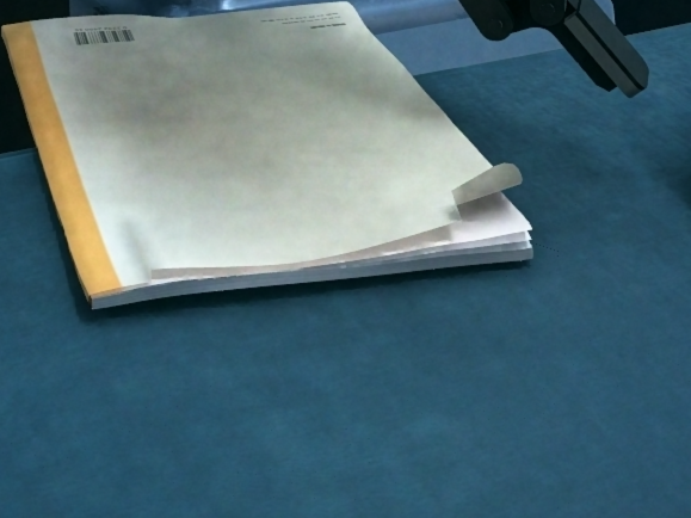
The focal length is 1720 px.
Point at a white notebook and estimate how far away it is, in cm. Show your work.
Position in the image: (398, 186)
Opposite edges: (43, 167), (450, 120)
Span in the image = √((450 - 43)² + (167 - 120)²) = 410 px
Physical span ≈ 14.7 cm
Distance = focal length · physical span / span in the image = 1720 · 14.7 / 410 = 61.7 cm
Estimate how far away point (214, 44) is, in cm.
68.2
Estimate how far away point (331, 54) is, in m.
0.68
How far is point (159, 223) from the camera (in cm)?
55.4
